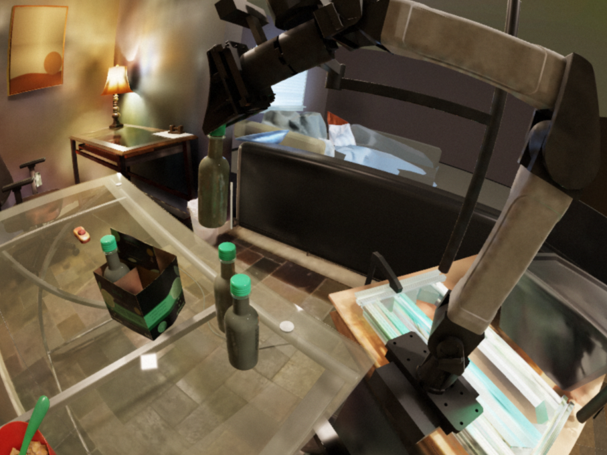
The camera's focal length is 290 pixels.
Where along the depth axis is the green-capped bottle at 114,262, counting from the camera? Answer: Depth: 374 millimetres.
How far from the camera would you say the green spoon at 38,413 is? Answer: That's 190 millimetres.
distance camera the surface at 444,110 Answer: Around 590 millimetres.
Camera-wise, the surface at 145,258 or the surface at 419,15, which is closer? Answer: The surface at 419,15 sits closer.
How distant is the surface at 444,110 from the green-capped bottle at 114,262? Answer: ~747 millimetres
